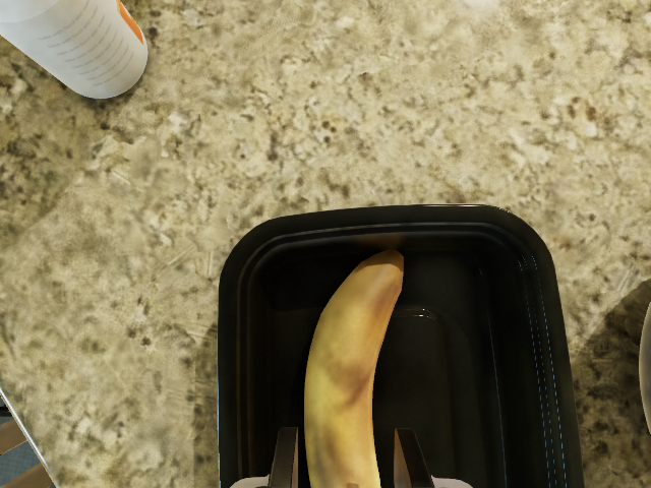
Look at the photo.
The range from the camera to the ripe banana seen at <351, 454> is eight inches.
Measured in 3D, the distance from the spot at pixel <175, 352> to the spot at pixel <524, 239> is seven inches.
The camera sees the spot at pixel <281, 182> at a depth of nine inches.
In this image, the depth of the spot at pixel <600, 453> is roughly nine inches.
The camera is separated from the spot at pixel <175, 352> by nine inches.
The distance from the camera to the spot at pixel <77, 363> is nine inches.
